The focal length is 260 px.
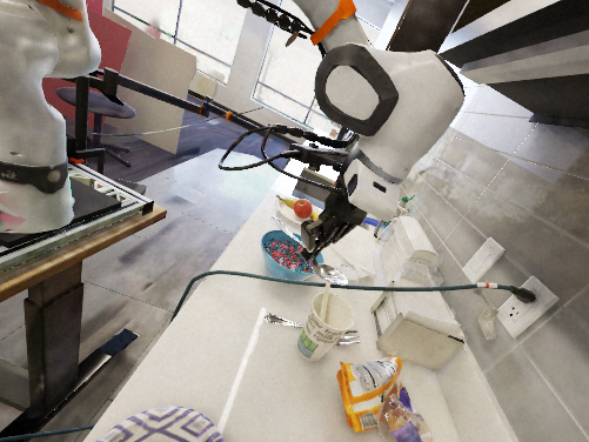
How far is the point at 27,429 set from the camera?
2.705ft

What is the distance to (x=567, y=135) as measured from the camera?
52.7cm

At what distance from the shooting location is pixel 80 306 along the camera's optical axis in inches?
29.95

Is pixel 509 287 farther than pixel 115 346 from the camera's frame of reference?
No

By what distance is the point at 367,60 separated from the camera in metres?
0.30

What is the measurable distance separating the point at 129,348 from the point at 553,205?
1.61 m

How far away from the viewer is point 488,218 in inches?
25.77

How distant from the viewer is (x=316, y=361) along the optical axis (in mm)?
505

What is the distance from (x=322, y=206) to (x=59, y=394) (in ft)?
4.54

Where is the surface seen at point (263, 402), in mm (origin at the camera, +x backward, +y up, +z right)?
(-411, -286, -43)

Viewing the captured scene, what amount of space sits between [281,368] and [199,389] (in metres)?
0.14

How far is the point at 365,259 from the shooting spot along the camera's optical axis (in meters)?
0.94

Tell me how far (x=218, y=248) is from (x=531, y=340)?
76.38 inches

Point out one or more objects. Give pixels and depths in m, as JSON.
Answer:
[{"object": "napkin holder", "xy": [422, 347], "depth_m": 0.560}, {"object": "silver spoon", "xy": [319, 267], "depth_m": 0.492}, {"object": "snack package", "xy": [396, 419], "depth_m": 0.413}, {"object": "paper cup", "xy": [318, 346], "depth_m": 0.472}]

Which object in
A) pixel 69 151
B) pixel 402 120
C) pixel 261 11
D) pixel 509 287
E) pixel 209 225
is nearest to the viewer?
pixel 402 120

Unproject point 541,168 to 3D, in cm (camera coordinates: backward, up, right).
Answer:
(-55.7, 12.4, 58.5)

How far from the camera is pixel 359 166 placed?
342 millimetres

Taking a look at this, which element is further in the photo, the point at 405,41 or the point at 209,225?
the point at 209,225
